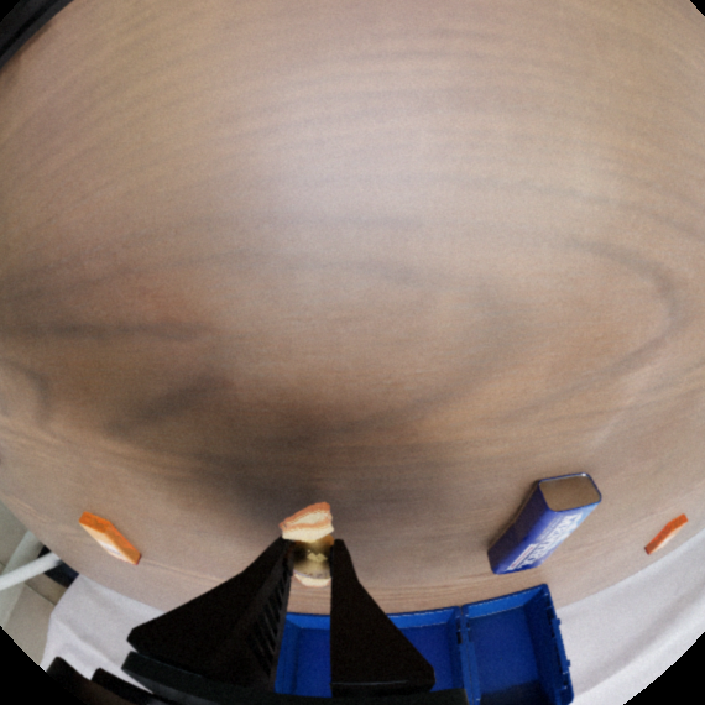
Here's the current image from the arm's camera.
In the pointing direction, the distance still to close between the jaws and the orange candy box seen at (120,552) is 5.9 cm.
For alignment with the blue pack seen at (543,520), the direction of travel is right.
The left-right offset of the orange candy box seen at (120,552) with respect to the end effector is 19.7 cm to the left.
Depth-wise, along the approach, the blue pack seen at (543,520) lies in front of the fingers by 0.9 cm.
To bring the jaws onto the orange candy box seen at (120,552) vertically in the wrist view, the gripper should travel 12.6 cm down.
